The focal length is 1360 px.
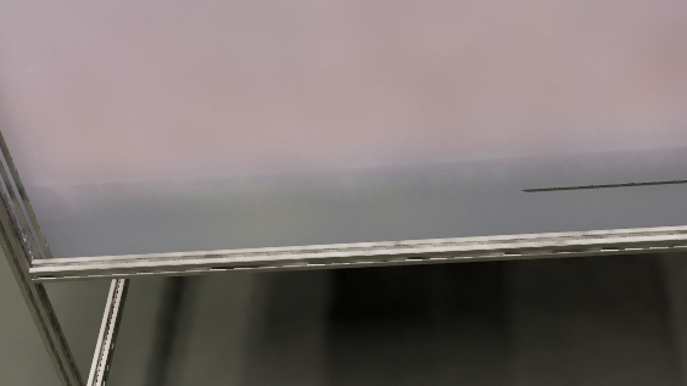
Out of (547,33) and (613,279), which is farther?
(613,279)

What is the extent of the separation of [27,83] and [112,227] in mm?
326

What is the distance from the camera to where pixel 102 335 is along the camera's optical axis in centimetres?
275.4

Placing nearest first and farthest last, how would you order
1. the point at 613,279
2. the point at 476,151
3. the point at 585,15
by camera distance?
the point at 585,15 → the point at 476,151 → the point at 613,279

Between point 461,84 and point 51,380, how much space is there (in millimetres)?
1316

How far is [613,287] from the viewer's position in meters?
2.880

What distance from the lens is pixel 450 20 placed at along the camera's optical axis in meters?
1.934

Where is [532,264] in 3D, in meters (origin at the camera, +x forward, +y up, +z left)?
(2.956, -0.153, -0.406)

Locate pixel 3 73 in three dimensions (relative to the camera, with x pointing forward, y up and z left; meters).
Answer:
(2.043, 0.182, 0.521)

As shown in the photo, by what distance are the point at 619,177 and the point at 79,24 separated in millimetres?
861

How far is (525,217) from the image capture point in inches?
86.74

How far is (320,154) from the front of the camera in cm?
212.9

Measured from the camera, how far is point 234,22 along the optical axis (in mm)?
1955

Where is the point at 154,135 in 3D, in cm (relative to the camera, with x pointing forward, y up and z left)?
(211.9, 9.0, 29.8)

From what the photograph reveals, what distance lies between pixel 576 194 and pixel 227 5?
641 mm

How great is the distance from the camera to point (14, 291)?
3105mm

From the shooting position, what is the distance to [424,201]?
7.185 ft

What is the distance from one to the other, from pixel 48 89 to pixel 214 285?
105.3cm

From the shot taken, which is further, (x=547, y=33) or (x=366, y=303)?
(x=366, y=303)

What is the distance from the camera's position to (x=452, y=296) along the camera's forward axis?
2.921 meters

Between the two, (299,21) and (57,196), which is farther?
(57,196)

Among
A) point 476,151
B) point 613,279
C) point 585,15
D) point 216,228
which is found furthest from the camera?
point 613,279

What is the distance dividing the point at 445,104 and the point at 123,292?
3.493 feet
